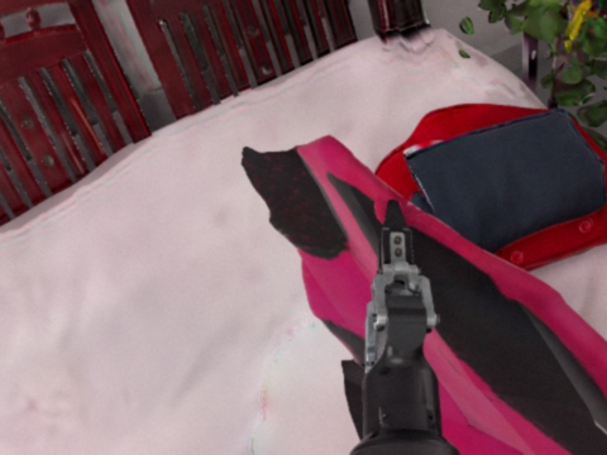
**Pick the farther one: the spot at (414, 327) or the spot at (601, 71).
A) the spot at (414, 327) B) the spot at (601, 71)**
B

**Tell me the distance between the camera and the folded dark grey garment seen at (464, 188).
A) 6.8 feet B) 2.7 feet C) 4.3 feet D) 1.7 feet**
C

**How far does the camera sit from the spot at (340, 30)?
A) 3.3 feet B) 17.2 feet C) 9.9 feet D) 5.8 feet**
D

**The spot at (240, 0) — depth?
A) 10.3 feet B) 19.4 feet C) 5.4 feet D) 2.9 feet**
C

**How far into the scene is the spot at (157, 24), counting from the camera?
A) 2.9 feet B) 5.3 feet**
B

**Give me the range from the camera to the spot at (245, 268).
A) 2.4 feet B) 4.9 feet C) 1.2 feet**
B

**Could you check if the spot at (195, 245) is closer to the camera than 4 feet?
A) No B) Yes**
A

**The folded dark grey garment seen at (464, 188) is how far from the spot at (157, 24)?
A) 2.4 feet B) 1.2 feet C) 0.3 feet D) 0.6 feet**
A

